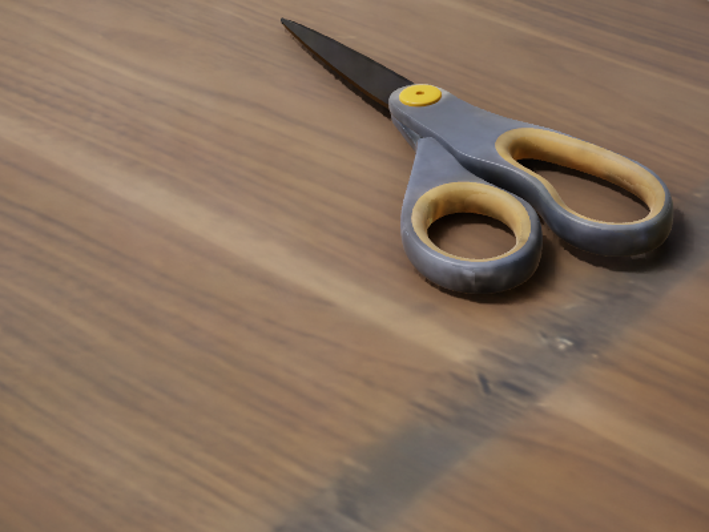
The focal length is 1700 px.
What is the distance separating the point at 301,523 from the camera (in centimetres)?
40.8

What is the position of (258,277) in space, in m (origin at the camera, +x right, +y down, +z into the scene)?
(-0.028, 0.003, 0.497)

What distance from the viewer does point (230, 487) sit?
16.51 inches

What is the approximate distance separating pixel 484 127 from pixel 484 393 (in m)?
0.124

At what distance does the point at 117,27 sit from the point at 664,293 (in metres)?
0.257

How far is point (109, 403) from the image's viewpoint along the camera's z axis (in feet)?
1.472

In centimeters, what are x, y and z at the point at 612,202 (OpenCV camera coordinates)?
(8.0, -2.0, 52.6)

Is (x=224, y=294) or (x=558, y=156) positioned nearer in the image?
(x=224, y=294)

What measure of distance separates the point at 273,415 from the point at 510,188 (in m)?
0.124

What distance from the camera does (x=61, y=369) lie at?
462mm

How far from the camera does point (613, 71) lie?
600mm

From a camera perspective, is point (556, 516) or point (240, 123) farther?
point (240, 123)

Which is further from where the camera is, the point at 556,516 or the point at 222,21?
the point at 222,21

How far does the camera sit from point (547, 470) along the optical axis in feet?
1.383

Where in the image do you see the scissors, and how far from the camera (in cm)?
[462,166], 52.5 cm

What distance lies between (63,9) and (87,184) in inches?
5.34

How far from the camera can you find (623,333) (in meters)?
0.469

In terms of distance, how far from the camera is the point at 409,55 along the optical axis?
0.615 metres
